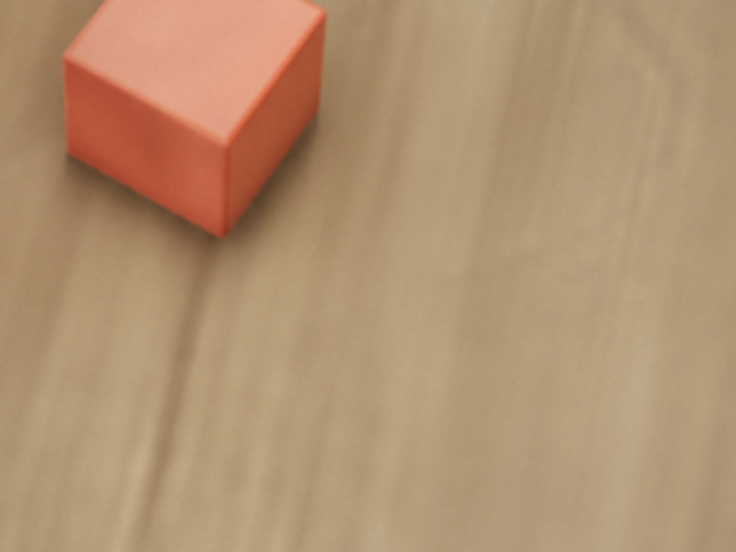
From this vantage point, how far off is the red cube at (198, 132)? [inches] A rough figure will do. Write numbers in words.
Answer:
twenty inches
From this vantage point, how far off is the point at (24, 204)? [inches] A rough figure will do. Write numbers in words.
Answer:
twenty-one inches
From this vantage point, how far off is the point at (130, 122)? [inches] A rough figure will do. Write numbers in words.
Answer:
twenty-one inches
